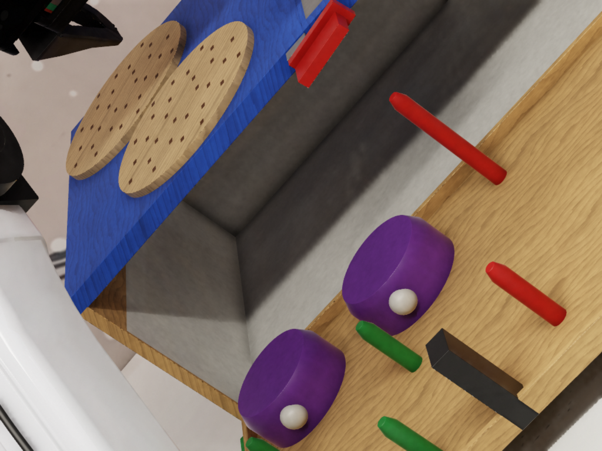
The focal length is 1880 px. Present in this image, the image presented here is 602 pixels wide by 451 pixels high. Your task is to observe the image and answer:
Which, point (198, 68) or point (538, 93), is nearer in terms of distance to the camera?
point (538, 93)

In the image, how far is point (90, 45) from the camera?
1101 millimetres

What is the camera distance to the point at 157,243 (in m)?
1.233

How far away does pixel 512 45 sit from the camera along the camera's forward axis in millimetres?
1146

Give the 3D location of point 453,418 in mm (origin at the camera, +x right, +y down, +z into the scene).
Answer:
(75, 95, 928)

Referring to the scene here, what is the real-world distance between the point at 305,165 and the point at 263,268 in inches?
3.49

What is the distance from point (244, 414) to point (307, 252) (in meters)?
0.187

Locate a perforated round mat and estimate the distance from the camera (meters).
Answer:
(210,64), 1.107 meters

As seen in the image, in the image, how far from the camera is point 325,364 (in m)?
1.047

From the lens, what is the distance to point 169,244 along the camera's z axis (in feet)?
4.089

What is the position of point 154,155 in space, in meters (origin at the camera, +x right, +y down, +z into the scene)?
(-0.085, -0.041, 1.094)

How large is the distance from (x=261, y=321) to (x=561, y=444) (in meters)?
0.355

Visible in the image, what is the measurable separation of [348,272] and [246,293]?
8.61 inches

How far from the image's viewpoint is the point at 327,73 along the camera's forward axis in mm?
1289

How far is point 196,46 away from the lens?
117.1 cm

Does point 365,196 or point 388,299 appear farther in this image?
point 365,196

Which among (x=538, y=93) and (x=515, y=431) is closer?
(x=515, y=431)

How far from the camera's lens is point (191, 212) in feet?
4.327
